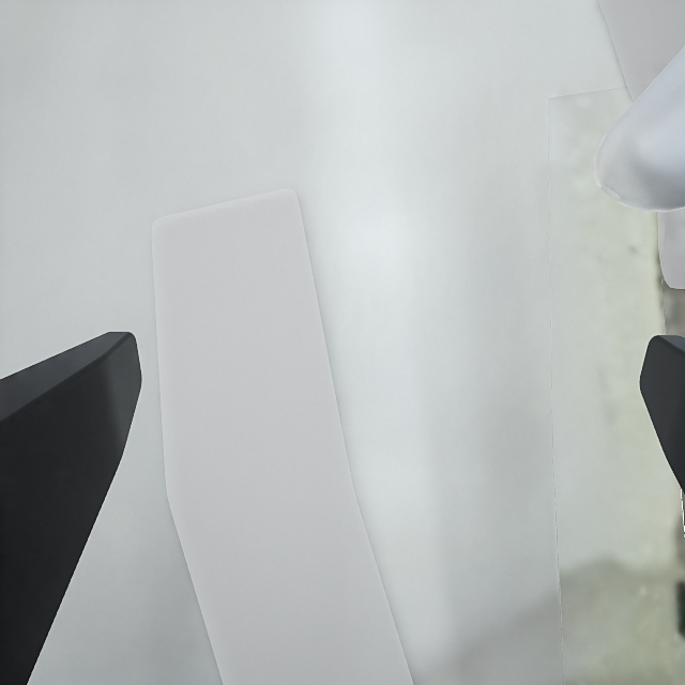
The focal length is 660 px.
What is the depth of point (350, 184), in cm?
28.9
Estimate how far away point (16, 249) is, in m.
0.282
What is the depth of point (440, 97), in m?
0.297
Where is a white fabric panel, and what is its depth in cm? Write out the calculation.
Position in the image: (304, 608)
Endpoints: (166, 479), (343, 437)
Size in pixels = sqrt((343 - 166)**2 + (479 - 437)**2) = 182 px
Actual size ~ 7.3 cm
Distance = focal length * actual size / size in pixels = 660 * 7.3 / 182 = 26.5 cm
